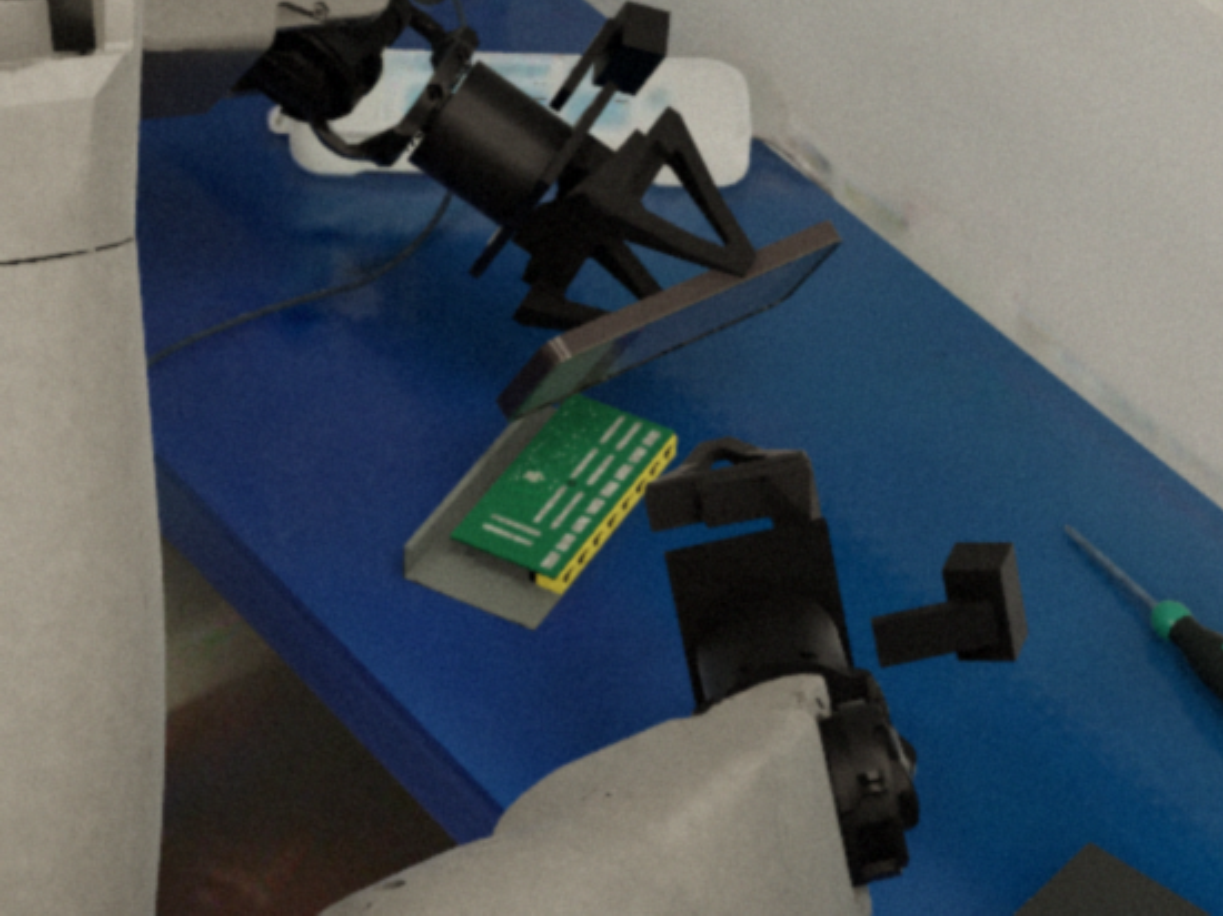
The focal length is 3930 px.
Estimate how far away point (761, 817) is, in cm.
133.2
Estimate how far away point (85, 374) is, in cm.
97.8
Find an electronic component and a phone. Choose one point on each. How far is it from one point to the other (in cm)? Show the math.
Electronic component: at (579, 445), depth ≈ 186.6 cm
Phone: at (559, 372), depth ≈ 175.5 cm
Offset in the image plane ≈ 3.5 cm
Depth offset = 186.6 - 175.5 = 11.1 cm
Straight-line distance = √(offset in the image plane² + depth offset²) = √(3.5² + 11.1²) = 11.6 cm
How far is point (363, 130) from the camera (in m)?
2.014
